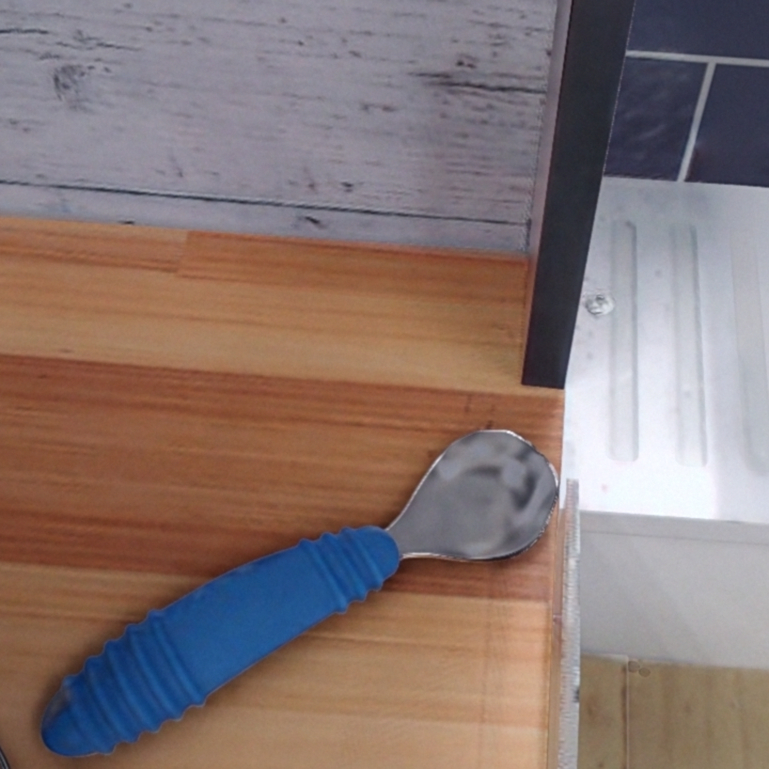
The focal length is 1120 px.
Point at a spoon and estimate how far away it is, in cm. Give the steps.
Position in the image: (157, 660)
Endpoints: (41, 720), (552, 465)
Size in the image = sqrt((552 - 41)^2 + (720 - 465)^2) = 571 px
Actual size: about 12.9 cm
Distance = focal length * actual size / size in the image = 1120 * 12.9 / 571 = 25.3 cm
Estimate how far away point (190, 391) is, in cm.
29.8
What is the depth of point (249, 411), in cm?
29.6
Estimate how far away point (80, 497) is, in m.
0.28
